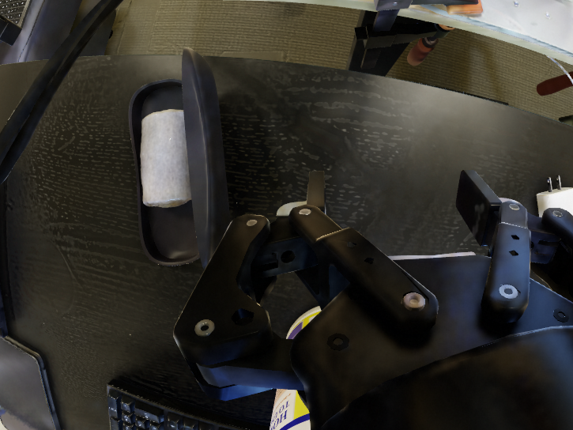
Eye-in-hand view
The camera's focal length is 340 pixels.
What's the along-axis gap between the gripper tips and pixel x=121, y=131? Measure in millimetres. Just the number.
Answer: 146
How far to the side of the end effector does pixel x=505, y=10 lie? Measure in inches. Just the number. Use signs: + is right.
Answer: 5.5
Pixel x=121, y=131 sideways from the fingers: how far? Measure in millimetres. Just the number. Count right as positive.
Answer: -246
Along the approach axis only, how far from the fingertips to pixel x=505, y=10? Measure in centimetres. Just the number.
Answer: 16.3
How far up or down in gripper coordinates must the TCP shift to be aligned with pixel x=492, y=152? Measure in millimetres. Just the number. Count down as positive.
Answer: 34
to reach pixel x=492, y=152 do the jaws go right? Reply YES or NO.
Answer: YES
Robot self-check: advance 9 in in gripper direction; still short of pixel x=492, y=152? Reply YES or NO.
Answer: NO
